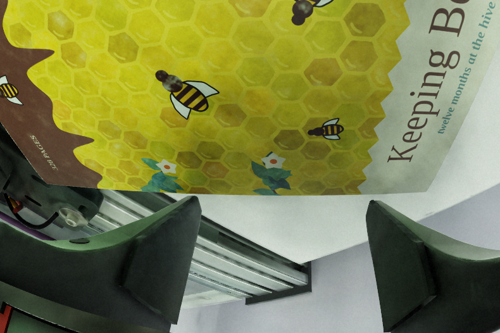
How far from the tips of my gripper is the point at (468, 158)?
101 millimeters
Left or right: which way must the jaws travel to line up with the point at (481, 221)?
Right
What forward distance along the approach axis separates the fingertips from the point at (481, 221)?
24 millimeters
